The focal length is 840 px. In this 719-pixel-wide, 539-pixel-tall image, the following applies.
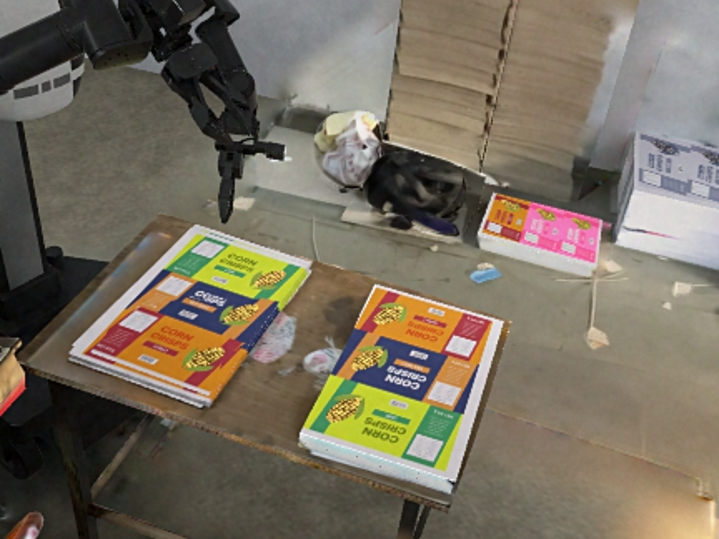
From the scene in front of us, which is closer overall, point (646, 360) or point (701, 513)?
point (701, 513)

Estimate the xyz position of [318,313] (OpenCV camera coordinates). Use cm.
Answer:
(-9.2, 10.2, 195.7)

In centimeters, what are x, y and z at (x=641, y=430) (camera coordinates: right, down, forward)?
(93.4, 53.3, 270.9)

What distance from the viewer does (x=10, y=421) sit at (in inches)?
85.53

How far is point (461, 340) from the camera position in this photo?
6.140 feet

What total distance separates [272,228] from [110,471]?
137.9 centimetres

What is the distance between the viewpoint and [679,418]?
276.3 centimetres

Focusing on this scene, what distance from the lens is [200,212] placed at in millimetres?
3403

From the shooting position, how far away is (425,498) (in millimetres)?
1586

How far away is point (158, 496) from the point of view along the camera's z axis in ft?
7.805

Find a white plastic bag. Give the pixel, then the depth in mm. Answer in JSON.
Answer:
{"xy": [361, 138], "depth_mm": 3628}

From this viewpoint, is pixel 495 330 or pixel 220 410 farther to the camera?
pixel 495 330

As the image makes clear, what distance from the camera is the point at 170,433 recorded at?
8.364 feet

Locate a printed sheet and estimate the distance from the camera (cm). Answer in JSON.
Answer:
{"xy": [192, 328], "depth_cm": 185.3}

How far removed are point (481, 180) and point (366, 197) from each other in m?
0.484

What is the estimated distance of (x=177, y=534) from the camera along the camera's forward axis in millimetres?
2061

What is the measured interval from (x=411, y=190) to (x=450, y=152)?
0.466m

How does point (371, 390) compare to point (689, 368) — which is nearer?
point (371, 390)

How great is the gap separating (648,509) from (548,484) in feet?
1.012
